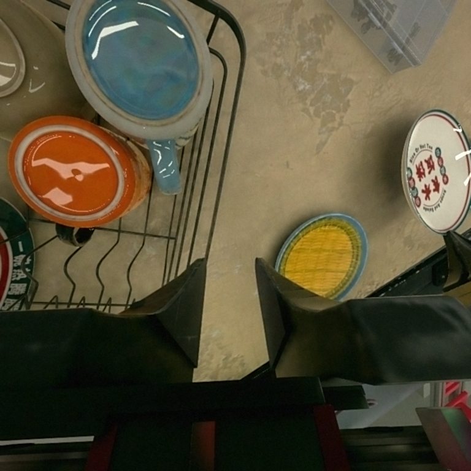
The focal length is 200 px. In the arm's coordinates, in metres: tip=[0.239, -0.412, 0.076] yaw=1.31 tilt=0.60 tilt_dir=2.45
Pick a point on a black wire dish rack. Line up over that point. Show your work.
Black wire dish rack: at (223, 13)
Going straight down, the gripper lands at: (212, 231)
Error right in the picture ≈ 0.022 m
Error up in the picture ≈ 0.165 m
Picture right, in the arm's axes = (cos(yaw), sin(yaw)) = (cos(1.31), sin(1.31)) = (0.258, 0.966)
Picture up, in the arm's axes = (-sin(yaw), cos(yaw)) = (-0.966, 0.258)
Move = error right × picture right + error up × picture up = 0.022 × (0.258, 0.966) + 0.165 × (-0.966, 0.258) = (-0.154, 0.064) m
New position = tip + move = (0.239, -0.412) + (-0.154, 0.064) = (0.085, -0.348) m
Distance to move = √((-0.154)² + 0.064²) = 0.167 m
Already lined up (within 0.02 m)? 0.167 ≥ 0.02, so no
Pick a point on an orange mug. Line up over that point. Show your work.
Orange mug: at (89, 169)
Going straight down, the gripper lands at: (212, 231)
Error right in the picture ≈ -0.090 m
Error up in the picture ≈ 0.063 m
Picture right, in the arm's axes = (cos(yaw), sin(yaw)) = (cos(1.31), sin(1.31)) = (0.258, 0.966)
Picture up, in the arm's axes = (-sin(yaw), cos(yaw)) = (-0.966, 0.258)
Move = error right × picture right + error up × picture up = -0.090 × (0.258, 0.966) + 0.063 × (-0.966, 0.258) = (-0.084, -0.071) m
New position = tip + move = (0.239, -0.412) + (-0.084, -0.071) = (0.155, -0.483) m
Distance to move = √((-0.084)² + (-0.071)²) = 0.110 m
Already lined up (within 0.02 m)? 0.110 ≥ 0.02, so no
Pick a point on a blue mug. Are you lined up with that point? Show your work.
Blue mug: at (134, 72)
Going straight down, the gripper lands at: (212, 231)
Error right in the picture ≈ -0.044 m
Error up in the picture ≈ 0.117 m
Picture right, in the arm's axes = (cos(yaw), sin(yaw)) = (cos(1.31), sin(1.31)) = (0.258, 0.966)
Picture up, in the arm's axes = (-sin(yaw), cos(yaw)) = (-0.966, 0.258)
Move = error right × picture right + error up × picture up = -0.044 × (0.258, 0.966) + 0.117 × (-0.966, 0.258) = (-0.124, -0.012) m
New position = tip + move = (0.239, -0.412) + (-0.124, -0.012) = (0.115, -0.424) m
Distance to move = √((-0.124)² + (-0.012)²) = 0.125 m
Lined up (within 0.02 m)? 0.125 ≥ 0.02, so no
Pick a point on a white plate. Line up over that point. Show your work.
White plate: at (441, 141)
Going straight down, the gripper lands at: (212, 231)
Error right in the picture ≈ 0.421 m
Error up in the picture ≈ 0.082 m
Picture right, in the arm's axes = (cos(yaw), sin(yaw)) = (cos(1.31), sin(1.31)) = (0.258, 0.966)
Picture up, in the arm's axes = (-sin(yaw), cos(yaw)) = (-0.966, 0.258)
Move = error right × picture right + error up × picture up = 0.421 × (0.258, 0.966) + 0.082 × (-0.966, 0.258) = (0.029, 0.428) m
New position = tip + move = (0.239, -0.412) + (0.029, 0.428) = (0.268, 0.016) m
Distance to move = √(0.029² + 0.428²) = 0.429 m
Already lined up (within 0.02 m)? 0.429 ≥ 0.02, so no
